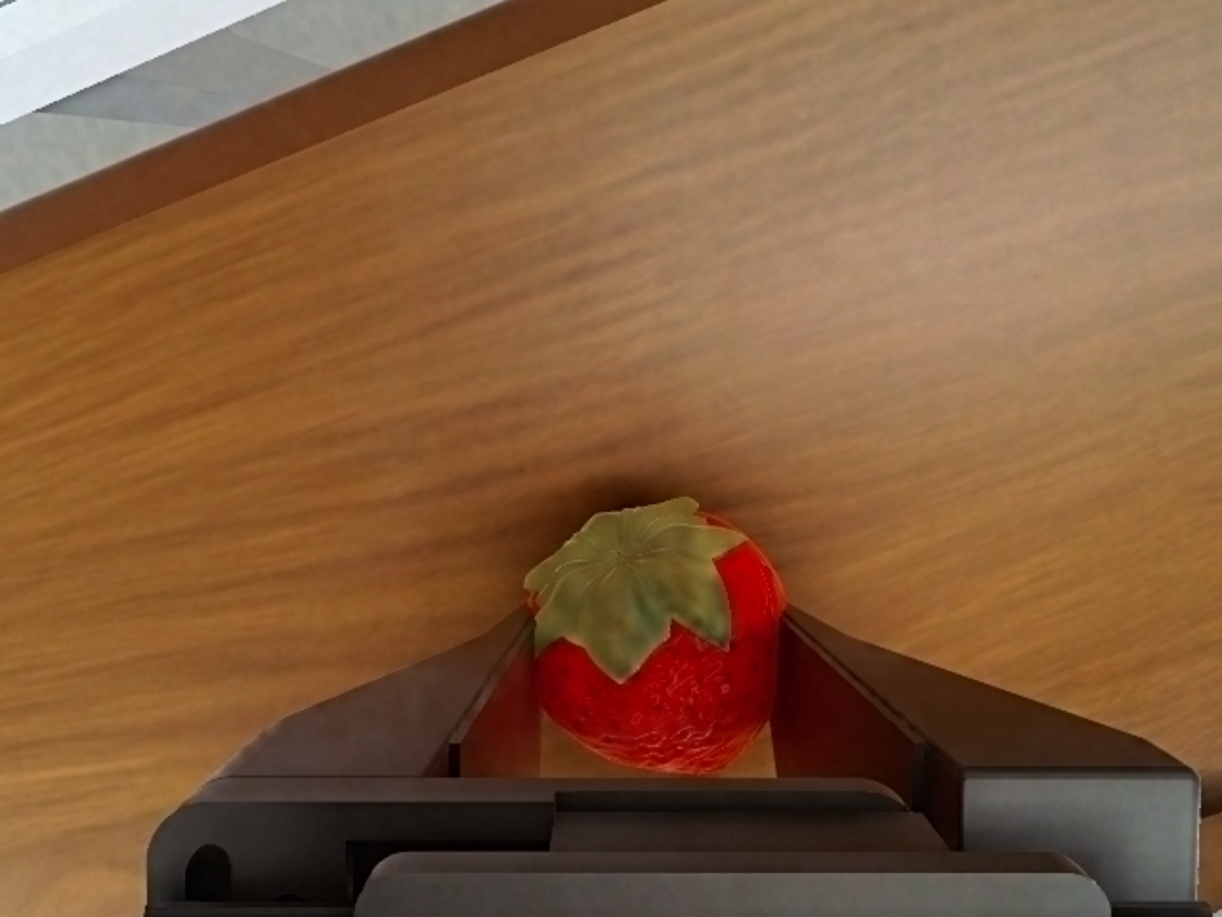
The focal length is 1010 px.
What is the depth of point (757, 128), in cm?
15.5
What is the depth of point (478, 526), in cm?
17.3
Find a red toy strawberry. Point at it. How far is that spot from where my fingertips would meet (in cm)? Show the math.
Where the fingertips would meet: pixel (660, 636), depth ≈ 16.3 cm
Red toy strawberry: pixel (661, 612), depth ≈ 13.8 cm
Forward = object depth - fingertip depth = 13.8 - 16.3 = -2.5 cm
Right of the fingertips ≈ -0.1 cm
Down from the fingertips ≈ -0.8 cm
Distance = sqrt(forward^2 + right^2 + down^2) = sqrt((-2.5)^2 + (-0.1)^2 + (-0.8)^2) = 2.6 cm
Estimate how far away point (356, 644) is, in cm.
17.9
